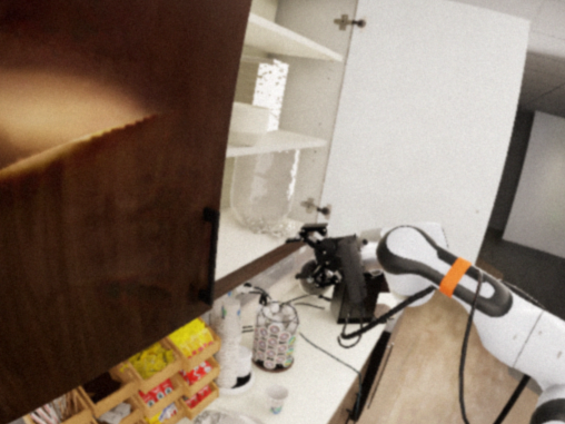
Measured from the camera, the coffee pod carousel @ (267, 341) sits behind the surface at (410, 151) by 0.275 metres.
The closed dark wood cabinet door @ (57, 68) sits 0.352 metres from the camera.
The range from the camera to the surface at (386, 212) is 1.170 metres.
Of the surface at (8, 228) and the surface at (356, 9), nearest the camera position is the surface at (8, 228).
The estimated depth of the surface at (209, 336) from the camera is 1.142 metres.
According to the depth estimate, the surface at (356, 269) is 0.676 metres from the camera.
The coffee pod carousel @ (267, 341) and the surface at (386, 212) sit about 0.688 metres from each other.
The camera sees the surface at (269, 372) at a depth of 1.413 metres.
